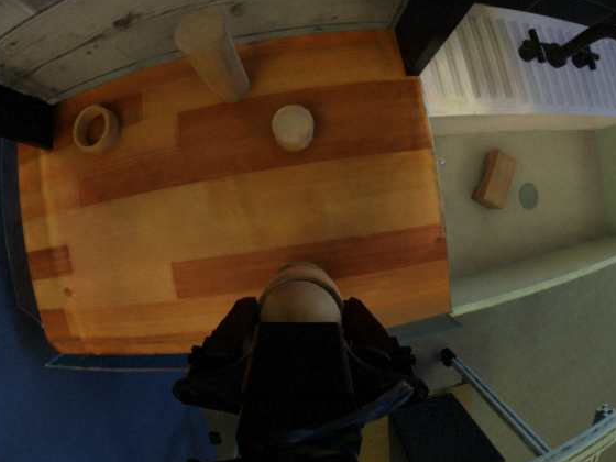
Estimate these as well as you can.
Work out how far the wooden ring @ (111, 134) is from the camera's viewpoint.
228 millimetres
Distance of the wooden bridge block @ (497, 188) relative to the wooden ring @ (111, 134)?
377 millimetres
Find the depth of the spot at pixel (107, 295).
247 millimetres
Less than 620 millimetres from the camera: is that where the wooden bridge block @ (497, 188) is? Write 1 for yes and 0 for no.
1
